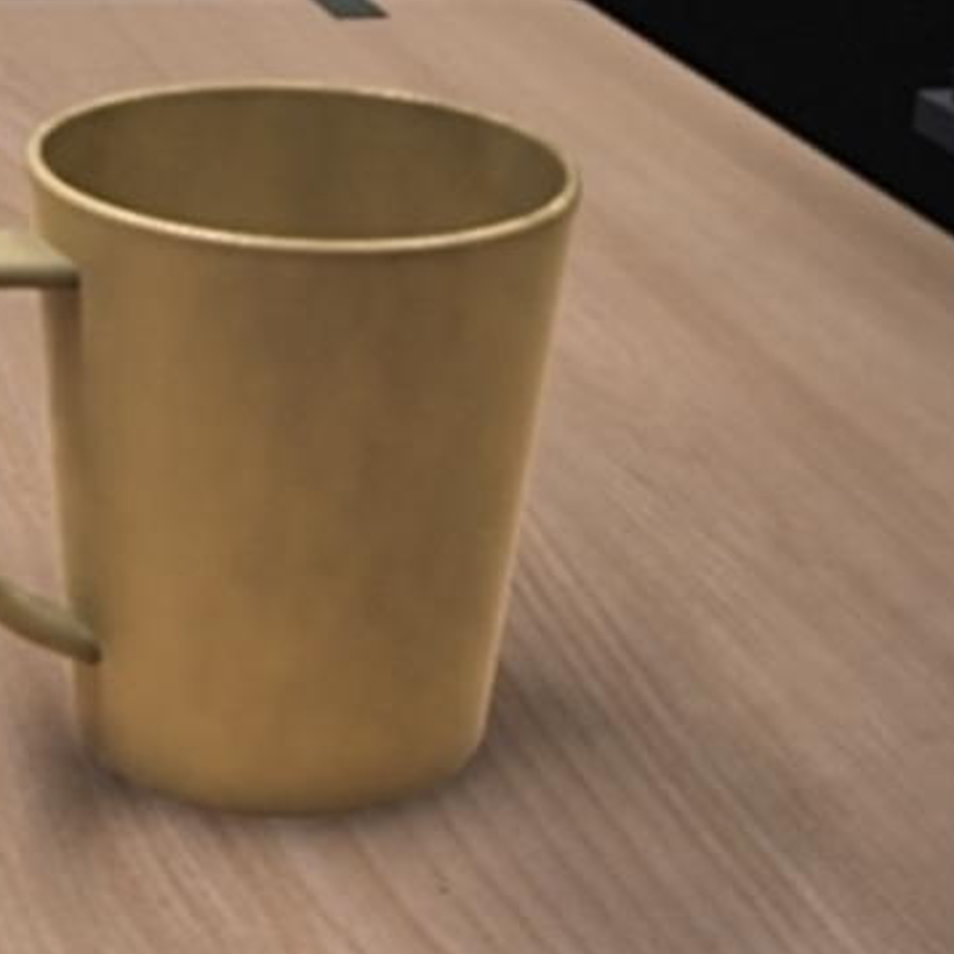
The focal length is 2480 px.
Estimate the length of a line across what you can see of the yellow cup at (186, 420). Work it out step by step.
Real size ~ 12.1 cm
Edges: (122, 777), (248, 82)
Apparent size = sqrt((248 - 122)**2 + (777 - 82)**2) = 706 px
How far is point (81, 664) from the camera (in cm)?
40.7
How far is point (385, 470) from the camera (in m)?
0.371
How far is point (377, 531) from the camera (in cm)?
37.6
